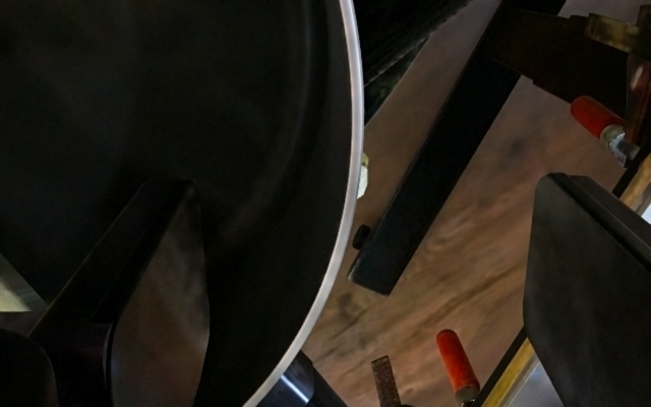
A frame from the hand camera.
gap between jaw tips and the surface at (138, 140) in cm? Reply in plain English.
Answer:
The distance separating the surface at (138, 140) from the fingertips is 14.6 cm.
Work out how much the end effector should move sideways and vertically to point at the surface at (173, 1). Give it in cm. Reply in plain English.
Answer:
For a straight-on approach to the surface at (173, 1), shift the end effector 5.1 cm to the left and 2.2 cm up.
How should I move, left or right, to get my gripper in line with the surface at (280, 76)? Reply in plain English.
Answer:
Aligning the TCP with the surface at (280, 76) requires a shift to the left.
